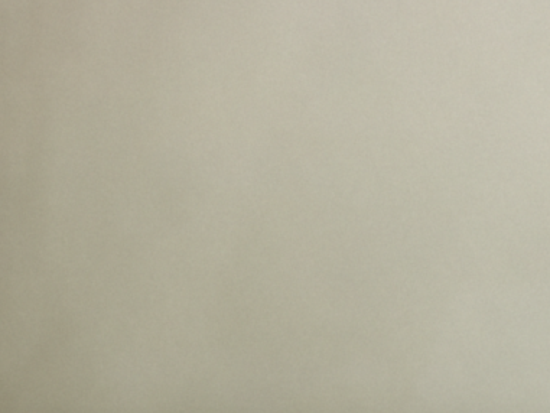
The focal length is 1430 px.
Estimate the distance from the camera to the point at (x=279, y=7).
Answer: 3.3 inches
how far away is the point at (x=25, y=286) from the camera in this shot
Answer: 3.2 inches
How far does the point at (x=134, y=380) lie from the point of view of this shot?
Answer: 3.2 inches
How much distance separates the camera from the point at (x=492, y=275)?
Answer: 3.2 inches
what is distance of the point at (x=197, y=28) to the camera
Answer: 3.3 inches
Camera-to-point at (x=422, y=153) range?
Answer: 3.2 inches
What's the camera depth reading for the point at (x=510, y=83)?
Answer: 3.2 inches
